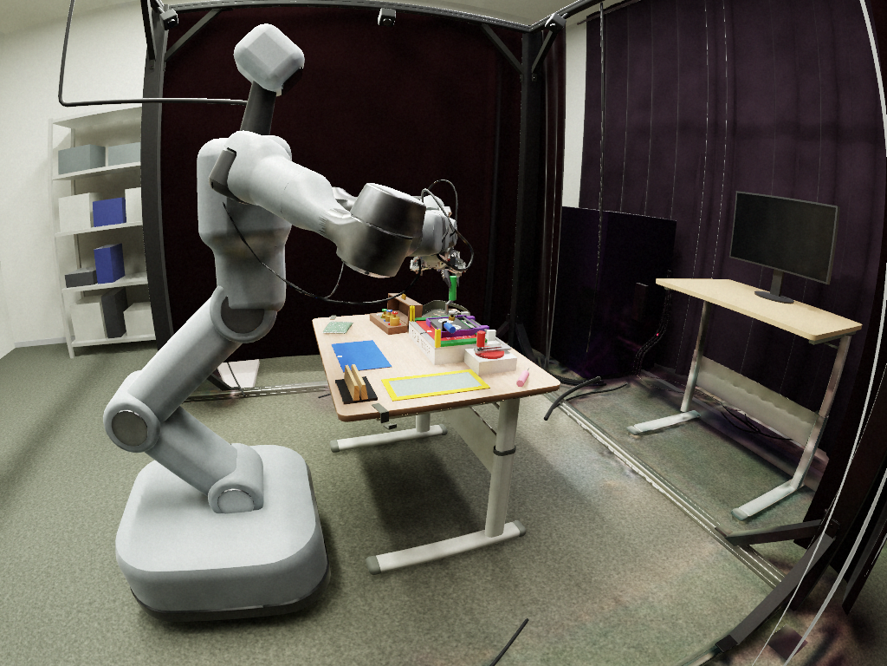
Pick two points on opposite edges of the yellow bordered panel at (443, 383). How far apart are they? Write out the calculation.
Physical size ≈ 25.5 cm
Edge pixels: (386, 390), (481, 379)
Apparent size = √((481 - 386)² + (390 - 379)²) = 96 px
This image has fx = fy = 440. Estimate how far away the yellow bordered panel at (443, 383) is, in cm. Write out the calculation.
Depth = focal length × physical size / apparent size = 440 × 25.5 / 96 = 116.9 cm
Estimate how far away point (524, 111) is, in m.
2.25
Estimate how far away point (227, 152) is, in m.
0.65
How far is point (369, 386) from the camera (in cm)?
109.0
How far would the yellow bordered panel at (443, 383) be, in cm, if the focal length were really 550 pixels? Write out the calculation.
Depth = focal length × physical size / apparent size = 550 × 25.5 / 96 = 146.1 cm
